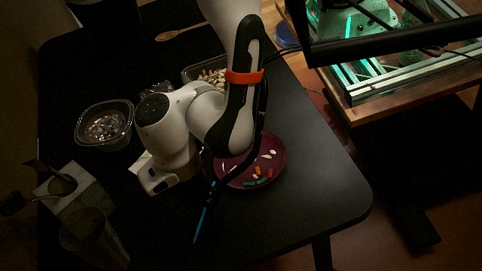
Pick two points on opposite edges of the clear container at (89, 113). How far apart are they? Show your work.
Physical size ≈ 14.9 cm
Edge pixels: (101, 150), (106, 100)
Size in pixels = √((106 − 101)² + (150 − 100)²) = 50 px
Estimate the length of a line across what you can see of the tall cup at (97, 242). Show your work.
Physical size ≈ 8.8 cm
Edge pixels: (76, 254), (115, 232)
Size in pixels = √((115 − 76)² + (254 − 232)²) = 45 px
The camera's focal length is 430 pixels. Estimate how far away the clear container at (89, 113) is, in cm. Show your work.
Distance from the camera = focal length × physical size ÷ size in pixels = 430 × 14.9 ÷ 50 = 128.1 cm
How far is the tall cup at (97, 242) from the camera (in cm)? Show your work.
Distance from the camera = focal length × physical size ÷ size in pixels = 430 × 8.8 ÷ 45 = 84.1 cm
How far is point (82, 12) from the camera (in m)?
1.449
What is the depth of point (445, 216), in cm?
162.7
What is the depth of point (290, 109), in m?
1.185
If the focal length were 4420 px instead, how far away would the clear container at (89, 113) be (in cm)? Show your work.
Distance from the camera = focal length × physical size ÷ size in pixels = 4420 × 14.9 ÷ 50 = 1317.2 cm
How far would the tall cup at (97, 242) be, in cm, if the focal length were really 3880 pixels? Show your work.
Distance from the camera = focal length × physical size ÷ size in pixels = 3880 × 8.8 ÷ 45 = 758.8 cm
